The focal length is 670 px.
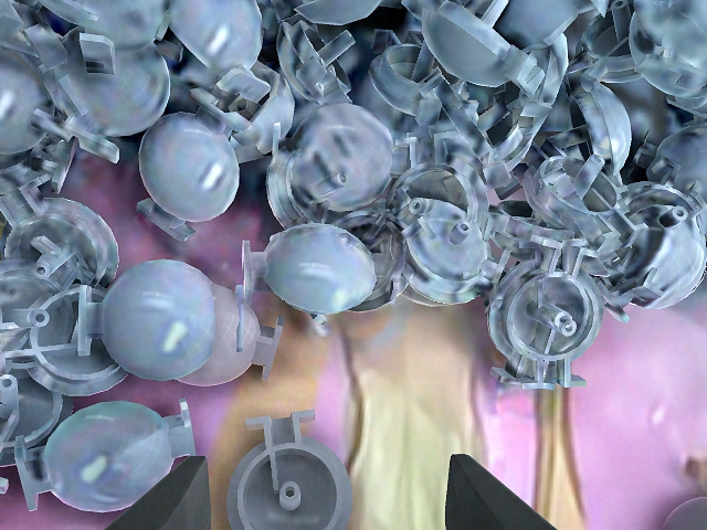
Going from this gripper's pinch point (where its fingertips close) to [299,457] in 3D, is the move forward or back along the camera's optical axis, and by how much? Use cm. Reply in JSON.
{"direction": "forward", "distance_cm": 2.4}

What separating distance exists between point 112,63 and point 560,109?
117 mm

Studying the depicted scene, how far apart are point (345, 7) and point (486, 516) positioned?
102 mm

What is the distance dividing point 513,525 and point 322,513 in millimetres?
60

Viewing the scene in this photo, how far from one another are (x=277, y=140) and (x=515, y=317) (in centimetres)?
6.6

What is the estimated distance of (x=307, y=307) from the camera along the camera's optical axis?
0.437ft

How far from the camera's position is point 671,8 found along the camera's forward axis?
0.135 metres

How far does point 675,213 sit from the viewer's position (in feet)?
0.482

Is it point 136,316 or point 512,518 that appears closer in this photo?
point 512,518

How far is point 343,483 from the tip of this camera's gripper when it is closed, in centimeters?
2.3

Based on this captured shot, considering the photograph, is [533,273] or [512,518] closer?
[512,518]

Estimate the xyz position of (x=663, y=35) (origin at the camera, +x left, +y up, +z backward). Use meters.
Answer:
(-0.064, 0.047, -0.137)

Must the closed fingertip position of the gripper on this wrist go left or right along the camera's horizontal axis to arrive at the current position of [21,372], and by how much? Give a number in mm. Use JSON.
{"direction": "left", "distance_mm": 64}

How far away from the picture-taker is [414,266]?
142 mm

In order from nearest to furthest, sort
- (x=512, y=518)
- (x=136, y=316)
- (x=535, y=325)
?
(x=512, y=518)
(x=136, y=316)
(x=535, y=325)

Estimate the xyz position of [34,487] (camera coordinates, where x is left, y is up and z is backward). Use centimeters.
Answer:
(6.0, -4.2, -12.6)

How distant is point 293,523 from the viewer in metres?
0.132

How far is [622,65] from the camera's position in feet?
0.508

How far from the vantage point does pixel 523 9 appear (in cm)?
14.0

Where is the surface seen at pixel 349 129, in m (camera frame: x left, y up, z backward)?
(0.001, 0.030, -0.147)

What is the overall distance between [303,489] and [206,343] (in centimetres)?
3.5

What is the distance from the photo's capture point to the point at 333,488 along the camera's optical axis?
133 mm

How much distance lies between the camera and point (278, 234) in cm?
14.3

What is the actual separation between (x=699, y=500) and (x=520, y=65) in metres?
0.101

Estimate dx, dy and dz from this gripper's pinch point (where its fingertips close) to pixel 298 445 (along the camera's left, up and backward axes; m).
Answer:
(0.007, 0.001, -0.021)

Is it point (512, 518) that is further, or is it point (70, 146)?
point (70, 146)

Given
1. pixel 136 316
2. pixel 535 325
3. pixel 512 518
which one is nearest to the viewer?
pixel 512 518
